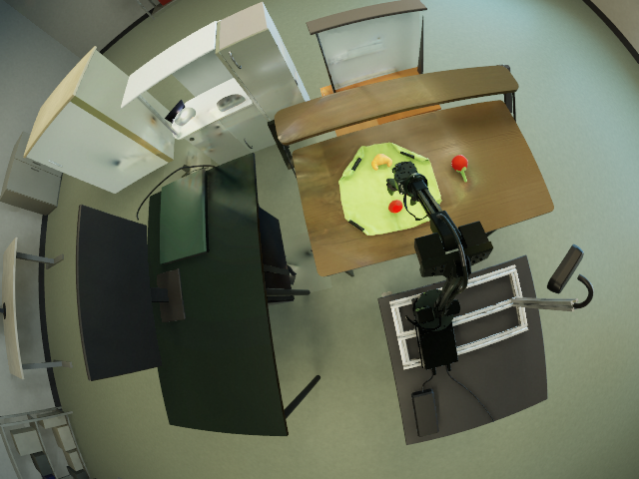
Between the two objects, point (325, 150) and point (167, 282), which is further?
point (167, 282)

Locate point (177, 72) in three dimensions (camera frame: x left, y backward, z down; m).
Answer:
(0.821, -1.240, -0.965)

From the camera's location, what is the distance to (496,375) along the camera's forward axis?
23.86 inches

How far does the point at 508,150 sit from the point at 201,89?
1.66 meters

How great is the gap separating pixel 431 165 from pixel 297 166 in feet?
1.44

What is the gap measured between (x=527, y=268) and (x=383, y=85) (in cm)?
69.6

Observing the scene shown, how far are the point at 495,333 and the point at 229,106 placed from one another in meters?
1.61

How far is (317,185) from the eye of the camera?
0.86m

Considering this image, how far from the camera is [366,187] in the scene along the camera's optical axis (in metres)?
0.82

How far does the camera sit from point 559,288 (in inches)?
11.89

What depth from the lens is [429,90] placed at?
2.287 feet

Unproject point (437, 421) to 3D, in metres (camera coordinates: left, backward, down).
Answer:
(-0.327, -0.597, 0.503)

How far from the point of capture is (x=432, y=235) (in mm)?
365

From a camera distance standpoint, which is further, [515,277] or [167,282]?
[167,282]

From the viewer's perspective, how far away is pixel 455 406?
0.62 metres

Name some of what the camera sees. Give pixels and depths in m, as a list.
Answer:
- green rectangular slab (181, 224): 1.046 m

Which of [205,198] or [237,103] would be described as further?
[237,103]

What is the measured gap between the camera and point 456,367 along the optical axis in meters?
0.64
